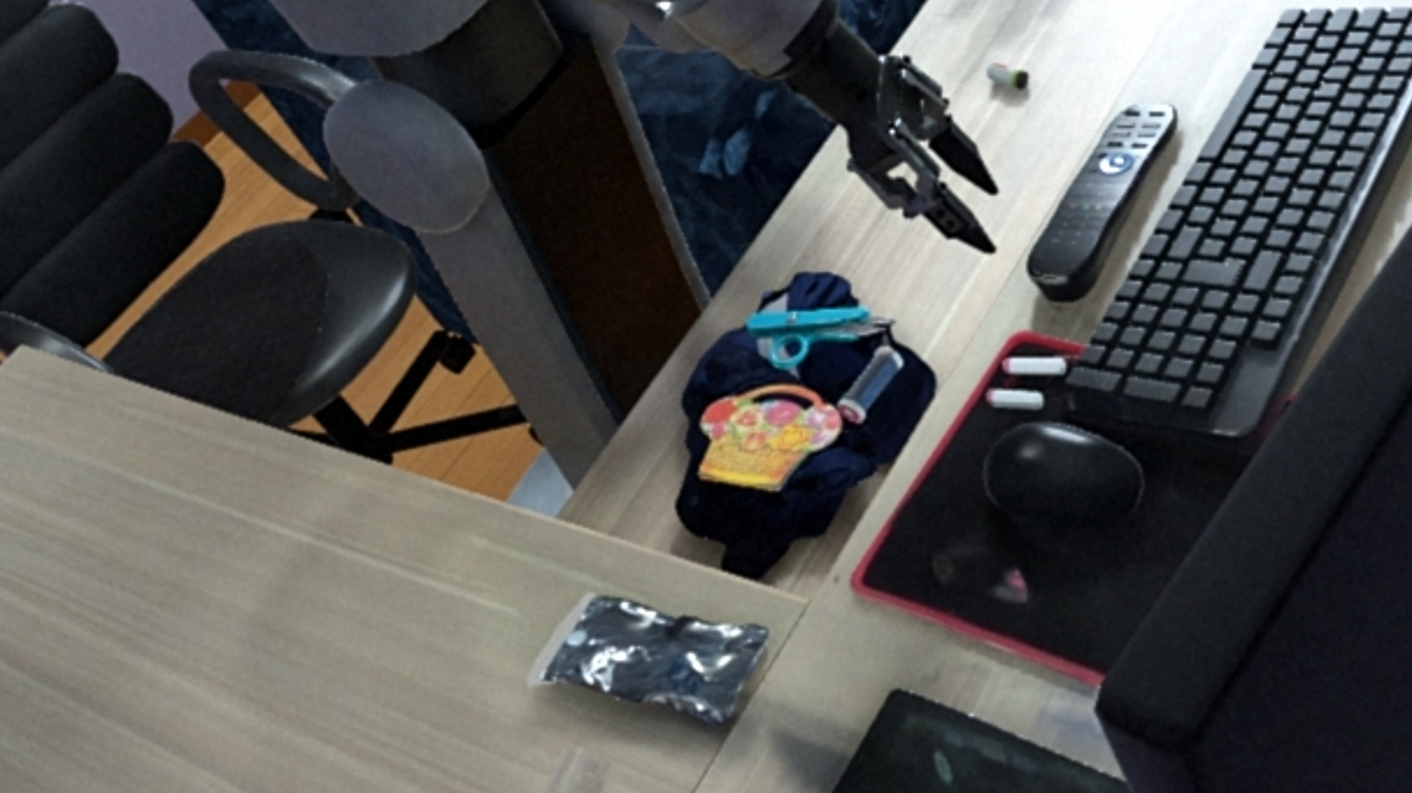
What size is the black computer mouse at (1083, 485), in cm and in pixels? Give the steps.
True span ≈ 9.1 cm
Opposite edges: (989, 454), (1137, 503)
Apparent span = √((1137 − 989)² + (503 − 454)²) = 156 px
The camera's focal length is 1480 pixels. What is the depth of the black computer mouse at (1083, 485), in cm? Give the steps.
Depth = focal length × true span ÷ apparent span = 1480 × 9.1 ÷ 156 = 86.3 cm
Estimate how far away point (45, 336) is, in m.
1.73
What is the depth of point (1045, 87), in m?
1.29
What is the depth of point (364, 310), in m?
1.97
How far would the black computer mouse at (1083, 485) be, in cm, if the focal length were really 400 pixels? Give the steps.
Depth = focal length × true span ÷ apparent span = 400 × 9.1 ÷ 156 = 23.3 cm
